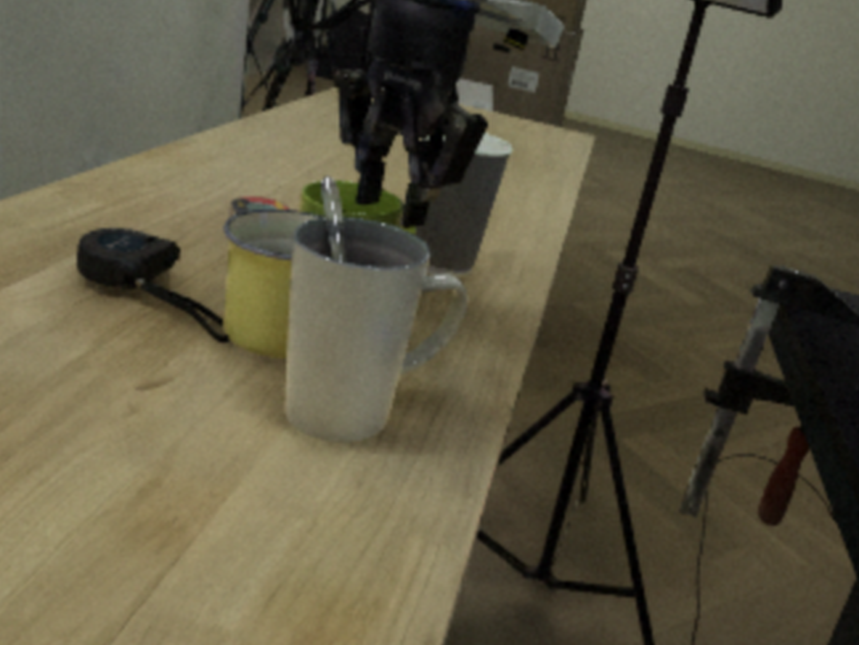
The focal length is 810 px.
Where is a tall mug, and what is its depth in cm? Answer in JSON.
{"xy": [377, 293], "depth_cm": 47.4}
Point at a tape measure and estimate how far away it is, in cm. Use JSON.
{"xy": [104, 258], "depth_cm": 61.8}
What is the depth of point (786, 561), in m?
1.607
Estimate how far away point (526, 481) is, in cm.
166.3
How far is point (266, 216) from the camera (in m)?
0.631
